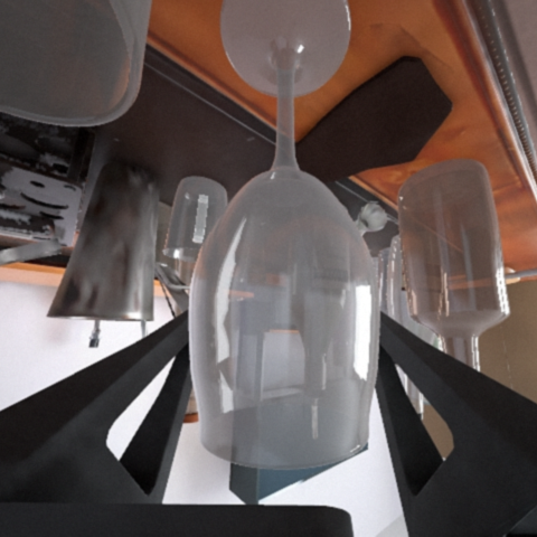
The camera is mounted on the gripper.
Question: Camera-to-steel mixing tin at (104, 248) range?
A. 92 centimeters
B. 25 centimeters
C. 48 centimeters
D. 13 centimeters
Answer: B.

Question: hmm, the flat dark brown mat at (332, 145)... left of my hand or right?
A. right
B. left
Answer: A.

Question: Please estimate the fingertips' distance from the clear glass bottle at (458, 285).
A. 18 centimeters
B. 8 centimeters
Answer: A.

Question: How far does the hand need to go straight ahead to be even with the flat dark brown mat at (332, 145)?
A. 49 centimeters
B. 10 centimeters
C. 17 centimeters
D. 29 centimeters
Answer: C.

Question: gripper to the steel mixing tin at (104, 248): go left or go right?
A. right
B. left
Answer: B.

